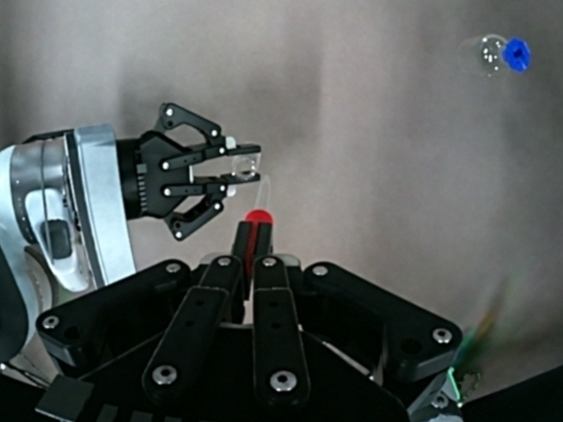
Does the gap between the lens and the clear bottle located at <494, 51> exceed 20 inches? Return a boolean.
false
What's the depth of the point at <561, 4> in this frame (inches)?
12.4 inches
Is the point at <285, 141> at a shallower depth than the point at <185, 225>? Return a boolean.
false
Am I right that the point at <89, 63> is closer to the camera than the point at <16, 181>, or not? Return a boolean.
false
